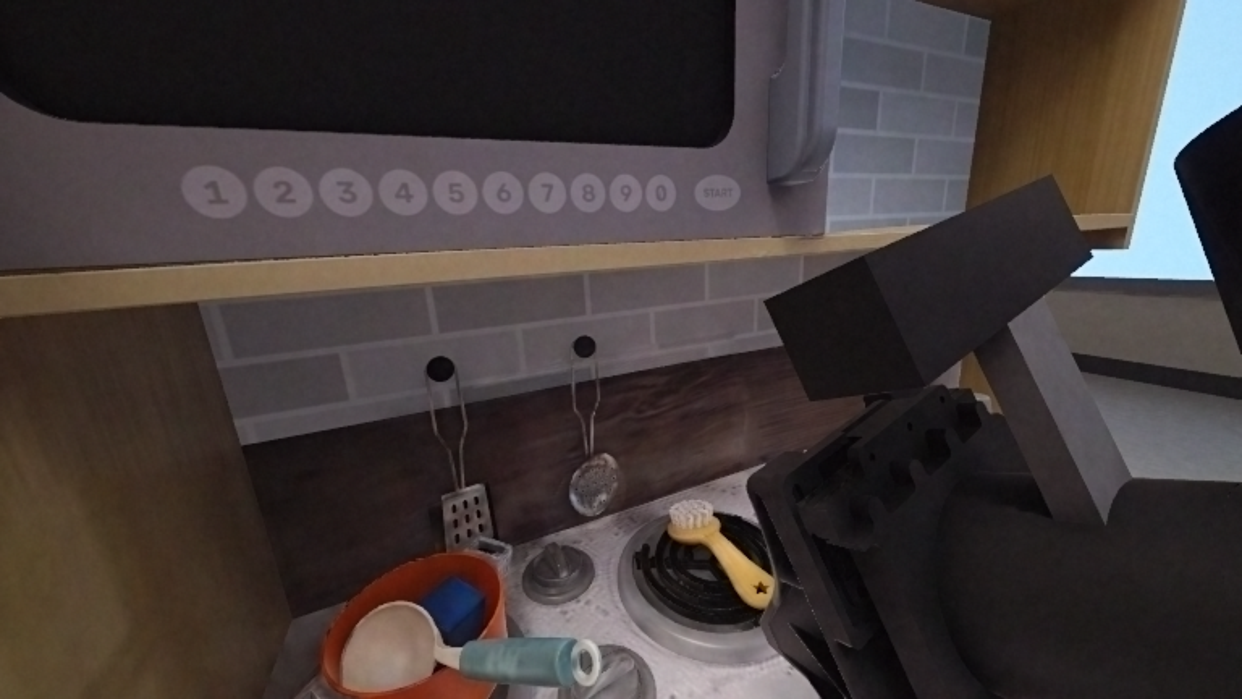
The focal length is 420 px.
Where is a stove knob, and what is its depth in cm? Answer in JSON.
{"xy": [561, 562], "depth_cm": 30.3}
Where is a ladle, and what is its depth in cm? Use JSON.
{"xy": [406, 659], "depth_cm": 21.8}
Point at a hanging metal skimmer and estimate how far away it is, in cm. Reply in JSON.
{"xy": [595, 463], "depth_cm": 35.3}
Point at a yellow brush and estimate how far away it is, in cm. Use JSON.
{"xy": [686, 525], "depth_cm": 31.2}
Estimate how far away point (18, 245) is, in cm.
10.6
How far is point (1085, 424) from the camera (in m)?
0.09
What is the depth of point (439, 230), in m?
0.14
